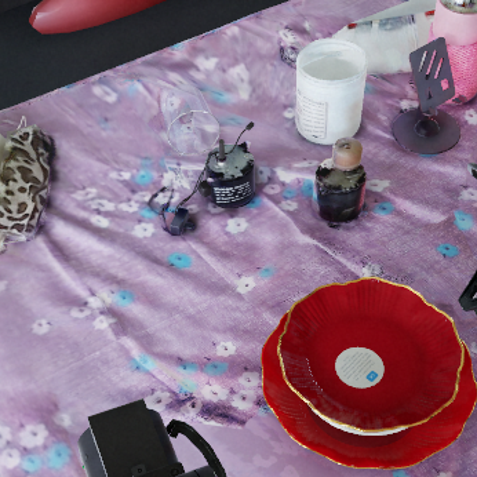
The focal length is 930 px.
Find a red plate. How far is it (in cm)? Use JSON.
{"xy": [342, 330], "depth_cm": 93.8}
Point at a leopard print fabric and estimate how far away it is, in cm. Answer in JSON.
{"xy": [22, 197], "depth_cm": 115.7}
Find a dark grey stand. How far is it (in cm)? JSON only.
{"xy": [436, 127], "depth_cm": 119.0}
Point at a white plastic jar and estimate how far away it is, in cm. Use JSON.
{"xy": [331, 84], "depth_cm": 112.4}
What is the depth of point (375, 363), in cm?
91.0
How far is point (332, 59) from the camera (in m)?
1.199
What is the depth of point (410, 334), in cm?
92.8
